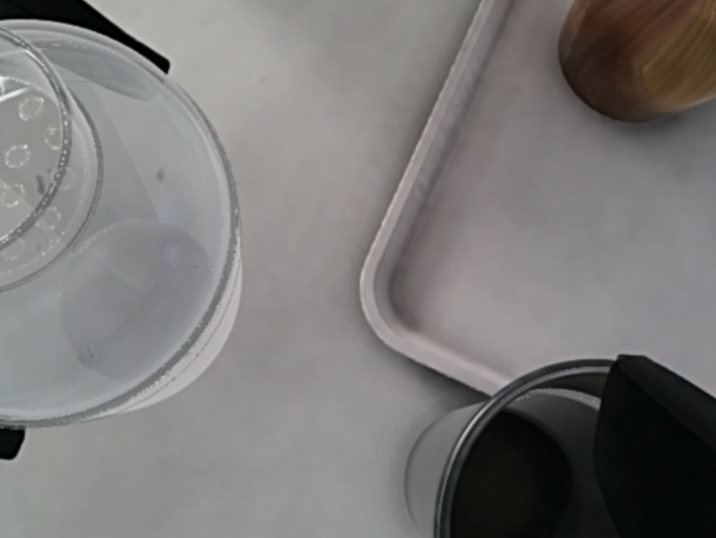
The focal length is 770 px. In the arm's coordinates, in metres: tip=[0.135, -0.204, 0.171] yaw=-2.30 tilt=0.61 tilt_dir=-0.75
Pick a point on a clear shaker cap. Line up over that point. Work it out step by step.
Clear shaker cap: pixel (106, 240)
Going straight down, the gripper lands at: (270, 399)
Gap right in the picture: about -0.030 m
Gap up in the picture: about 0.027 m
Picture right, in the arm's axes = (cos(yaw), sin(yaw)) = (cos(-2.30), sin(-2.30)) = (-0.666, -0.746)
Picture up, in the arm's axes = (-sin(yaw), cos(yaw)) = (0.746, -0.666)
Move = gap right * picture right + gap up * picture up = -0.030 * (-0.666, -0.746) + 0.027 * (0.746, -0.666) = (0.040, 0.004) m
Target = tip + move = (0.135, -0.204) + (0.040, 0.004) = (0.175, -0.200) m
Distance to move = sqrt(0.040^2 + 0.004^2) = 0.040 m
Lined up before moving (within 0.02 m)? 0.040 >= 0.02, so no
